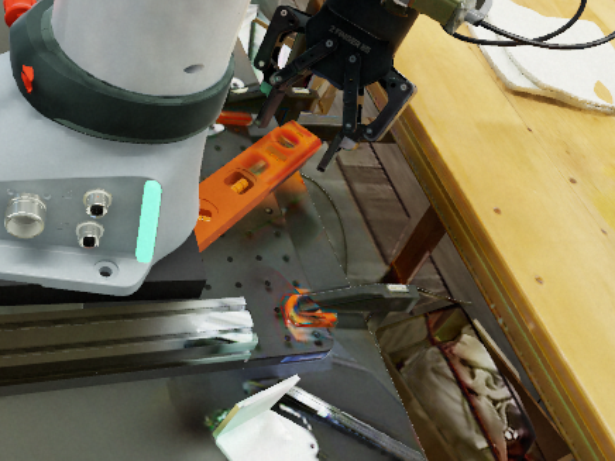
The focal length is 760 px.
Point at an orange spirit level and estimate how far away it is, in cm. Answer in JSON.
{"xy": [224, 209], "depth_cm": 62.0}
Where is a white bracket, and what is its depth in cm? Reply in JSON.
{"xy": [244, 440], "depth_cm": 51.1}
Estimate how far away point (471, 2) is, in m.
0.54
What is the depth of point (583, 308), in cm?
66.1
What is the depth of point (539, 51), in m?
0.95
